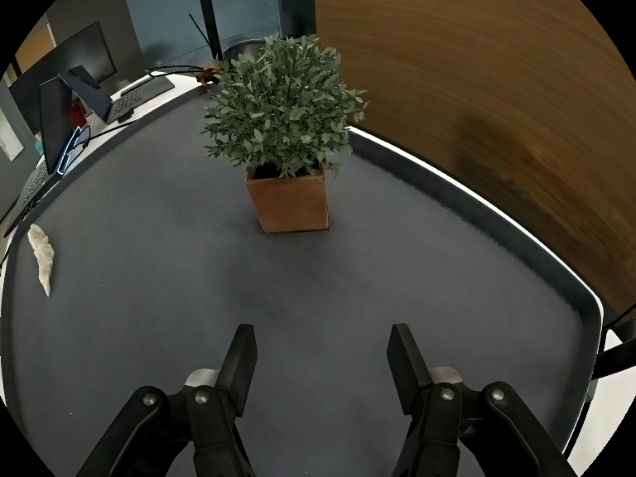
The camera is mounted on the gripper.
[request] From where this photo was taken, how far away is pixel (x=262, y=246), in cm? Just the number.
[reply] 21.2
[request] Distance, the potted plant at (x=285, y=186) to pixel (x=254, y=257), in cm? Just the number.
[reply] 7.7
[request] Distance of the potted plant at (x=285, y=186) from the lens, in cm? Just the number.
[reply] 15.8
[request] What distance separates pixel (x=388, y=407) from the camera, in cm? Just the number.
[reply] 13.2
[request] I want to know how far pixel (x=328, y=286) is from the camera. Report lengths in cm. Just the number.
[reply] 18.7
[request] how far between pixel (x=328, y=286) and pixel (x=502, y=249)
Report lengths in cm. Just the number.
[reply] 17.7
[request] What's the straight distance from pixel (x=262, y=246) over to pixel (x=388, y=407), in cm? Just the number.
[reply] 16.4
